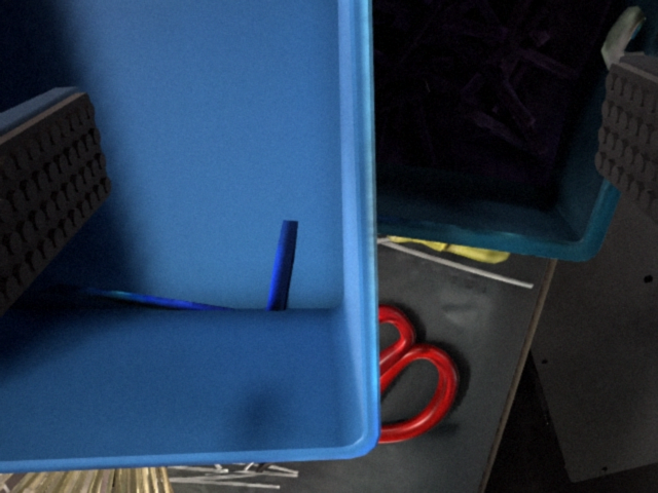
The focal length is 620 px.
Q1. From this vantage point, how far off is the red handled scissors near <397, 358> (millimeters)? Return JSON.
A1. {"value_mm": 412}

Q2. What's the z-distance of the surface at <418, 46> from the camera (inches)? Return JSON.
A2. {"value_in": 10.7}

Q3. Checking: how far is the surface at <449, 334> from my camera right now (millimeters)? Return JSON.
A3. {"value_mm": 420}

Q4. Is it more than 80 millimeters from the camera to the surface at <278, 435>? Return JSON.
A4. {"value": true}

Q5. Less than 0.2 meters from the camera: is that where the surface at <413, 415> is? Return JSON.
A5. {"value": false}

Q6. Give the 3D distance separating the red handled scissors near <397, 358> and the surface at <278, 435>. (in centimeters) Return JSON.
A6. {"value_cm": 25.2}

